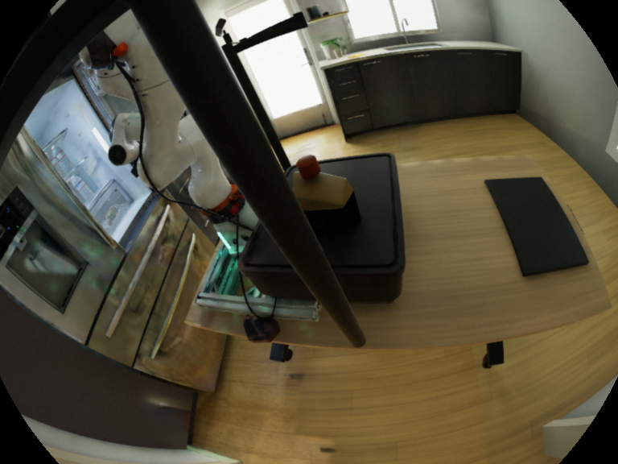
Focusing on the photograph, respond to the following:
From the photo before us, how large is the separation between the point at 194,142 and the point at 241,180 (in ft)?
1.47

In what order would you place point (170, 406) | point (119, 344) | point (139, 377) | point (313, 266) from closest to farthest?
1. point (313, 266)
2. point (119, 344)
3. point (139, 377)
4. point (170, 406)

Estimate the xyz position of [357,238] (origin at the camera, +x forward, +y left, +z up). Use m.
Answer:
(0.415, -0.087, -0.012)

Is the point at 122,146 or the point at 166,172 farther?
the point at 122,146

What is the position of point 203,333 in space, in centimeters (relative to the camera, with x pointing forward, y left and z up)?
(114.0, 58.7, -56.9)

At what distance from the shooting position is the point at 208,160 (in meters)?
0.53

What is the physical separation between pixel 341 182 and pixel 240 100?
27.5cm

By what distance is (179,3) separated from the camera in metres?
0.06

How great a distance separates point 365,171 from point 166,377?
3.947ft

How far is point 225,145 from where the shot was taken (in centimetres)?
12.3

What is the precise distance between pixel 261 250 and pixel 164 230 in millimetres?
860

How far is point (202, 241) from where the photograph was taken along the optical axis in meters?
1.34

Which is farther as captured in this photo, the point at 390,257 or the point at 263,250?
the point at 263,250

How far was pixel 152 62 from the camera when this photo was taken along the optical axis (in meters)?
0.27

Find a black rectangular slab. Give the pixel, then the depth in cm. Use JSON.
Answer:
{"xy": [557, 242], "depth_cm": 35.3}

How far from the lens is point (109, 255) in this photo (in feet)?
2.31

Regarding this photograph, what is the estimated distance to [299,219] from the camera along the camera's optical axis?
18.0 centimetres

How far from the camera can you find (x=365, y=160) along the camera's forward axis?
606 millimetres
